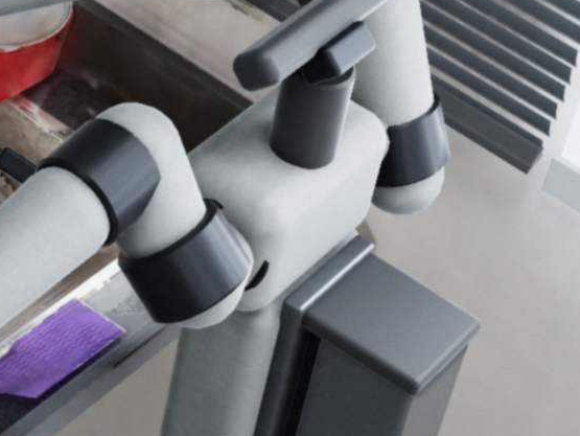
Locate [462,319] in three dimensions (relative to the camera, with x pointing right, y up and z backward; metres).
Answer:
(0.153, -0.090, -1.882)

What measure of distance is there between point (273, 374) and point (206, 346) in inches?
2.59

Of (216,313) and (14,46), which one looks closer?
(216,313)

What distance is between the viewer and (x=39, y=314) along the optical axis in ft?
7.548

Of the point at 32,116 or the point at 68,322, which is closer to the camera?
the point at 68,322

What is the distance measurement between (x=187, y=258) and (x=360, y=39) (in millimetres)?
232

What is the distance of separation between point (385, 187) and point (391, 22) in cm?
16.7

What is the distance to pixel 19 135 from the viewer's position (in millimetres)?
2452

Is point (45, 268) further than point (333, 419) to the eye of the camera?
No

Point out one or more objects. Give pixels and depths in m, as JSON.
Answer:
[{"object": "purple wavy cloth", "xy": [6, 374], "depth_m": 2.113}]

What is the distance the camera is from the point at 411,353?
1840mm

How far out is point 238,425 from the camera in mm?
1949

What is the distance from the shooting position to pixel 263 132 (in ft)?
6.022

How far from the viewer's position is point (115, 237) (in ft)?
5.545

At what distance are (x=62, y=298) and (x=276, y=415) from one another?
374 mm

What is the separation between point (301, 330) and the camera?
1878 millimetres

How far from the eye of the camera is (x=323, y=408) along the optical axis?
1.910 meters

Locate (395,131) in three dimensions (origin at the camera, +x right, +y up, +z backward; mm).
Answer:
(95, 78, -1921)
